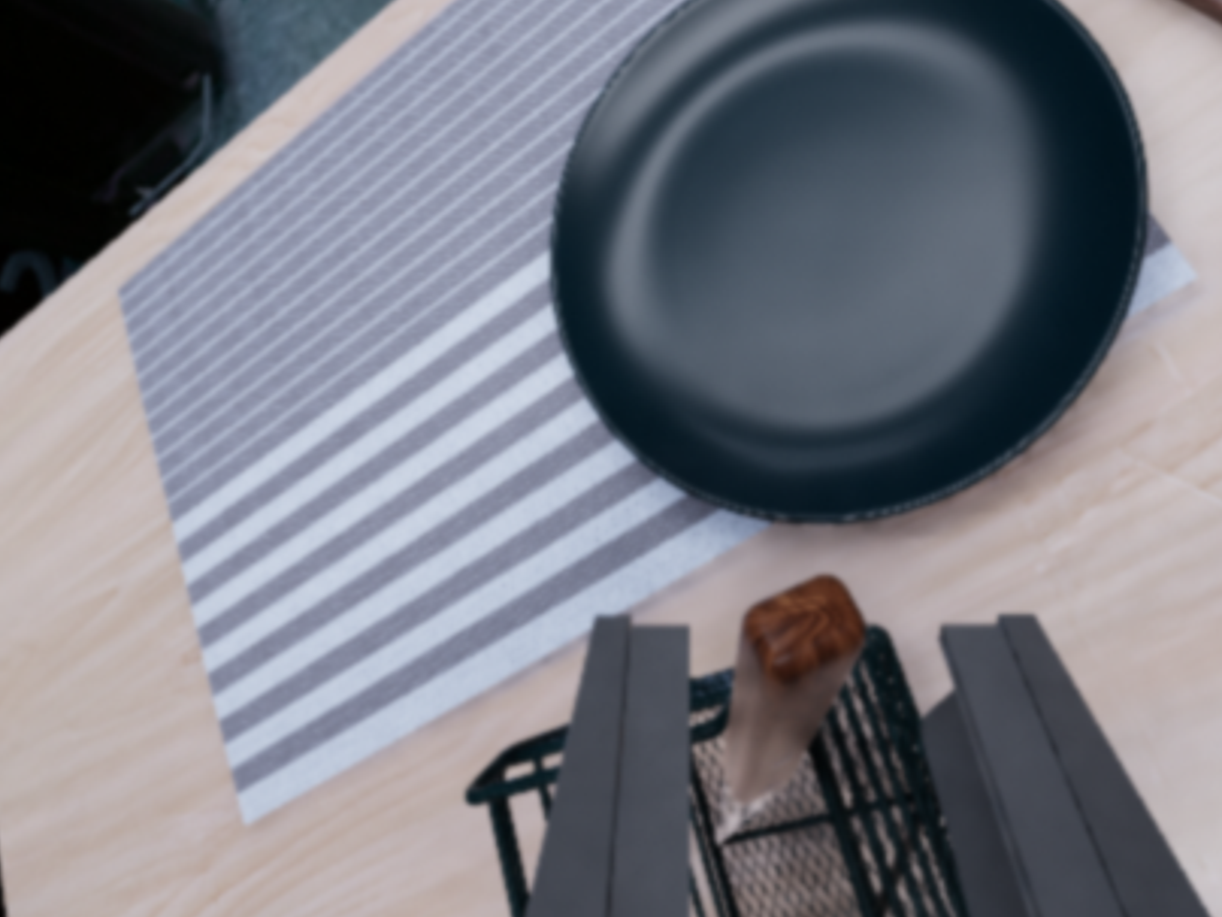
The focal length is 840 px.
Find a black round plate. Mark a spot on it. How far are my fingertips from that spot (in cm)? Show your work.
Where the fingertips would meet: at (810, 683), depth ~ 11.2 cm
Black round plate: at (933, 282), depth ~ 29.1 cm
Ahead = object depth - fingertip depth = 29.1 - 11.2 = 17.9 cm
Right of the fingertips ~ 6.9 cm
Down from the fingertips ~ -6.8 cm
Straight-line distance = sqrt(ahead**2 + right**2 + down**2) = sqrt(17.9**2 + 6.9**2 + (-6.8)**2) = 20.4 cm
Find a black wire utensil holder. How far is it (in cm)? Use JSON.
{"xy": [927, 815], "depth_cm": 21.6}
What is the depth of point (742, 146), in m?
0.328
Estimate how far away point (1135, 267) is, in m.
0.251
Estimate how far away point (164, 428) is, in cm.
44.9
